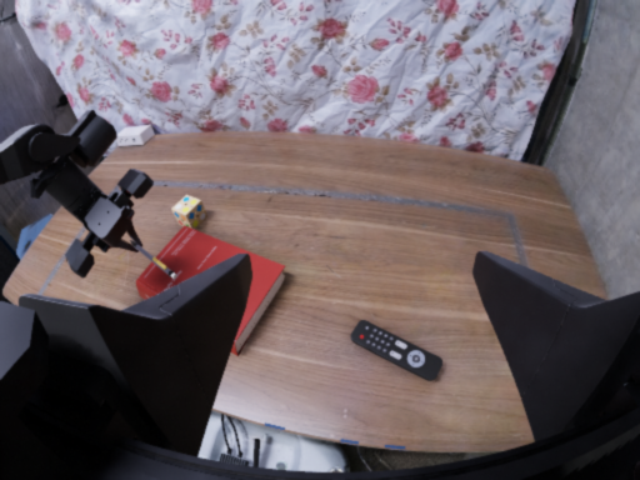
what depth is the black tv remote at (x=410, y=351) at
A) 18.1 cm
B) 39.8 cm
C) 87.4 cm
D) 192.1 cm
B
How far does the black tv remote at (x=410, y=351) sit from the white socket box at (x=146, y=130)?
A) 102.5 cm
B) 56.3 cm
A
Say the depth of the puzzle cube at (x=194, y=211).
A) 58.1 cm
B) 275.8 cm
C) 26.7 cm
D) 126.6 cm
A
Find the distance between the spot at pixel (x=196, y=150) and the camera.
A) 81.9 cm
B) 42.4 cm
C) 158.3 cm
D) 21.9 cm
A
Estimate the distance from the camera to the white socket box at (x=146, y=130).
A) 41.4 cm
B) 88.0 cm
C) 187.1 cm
B
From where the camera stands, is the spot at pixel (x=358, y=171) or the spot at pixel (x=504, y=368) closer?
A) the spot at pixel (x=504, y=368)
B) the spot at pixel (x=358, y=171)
A
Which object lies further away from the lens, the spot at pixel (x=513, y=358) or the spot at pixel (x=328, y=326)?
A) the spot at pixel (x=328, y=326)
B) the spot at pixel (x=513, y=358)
A
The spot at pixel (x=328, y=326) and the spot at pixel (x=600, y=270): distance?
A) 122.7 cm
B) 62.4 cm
B
